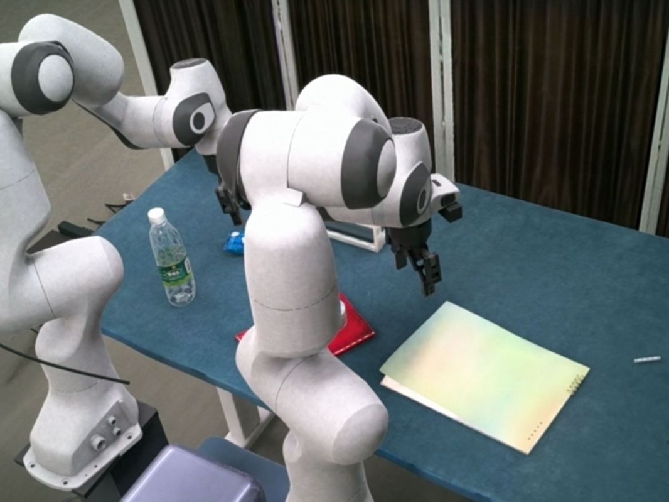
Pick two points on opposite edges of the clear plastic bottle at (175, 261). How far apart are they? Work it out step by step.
True size ≈ 6.3 cm
Opposite edges: (157, 268), (188, 257)
Size in pixels = √((188 − 157)² + (268 − 257)²) = 33 px
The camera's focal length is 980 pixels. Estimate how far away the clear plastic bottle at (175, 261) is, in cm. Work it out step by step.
Distance from the camera = focal length × true size / size in pixels = 980 × 6.3 / 33 = 187.1 cm
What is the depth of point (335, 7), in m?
2.439
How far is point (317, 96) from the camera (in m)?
1.204
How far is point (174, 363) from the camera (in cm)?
187.2
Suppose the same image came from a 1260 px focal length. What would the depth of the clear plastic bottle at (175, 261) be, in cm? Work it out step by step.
Distance from the camera = focal length × true size / size in pixels = 1260 × 6.3 / 33 = 240.5 cm
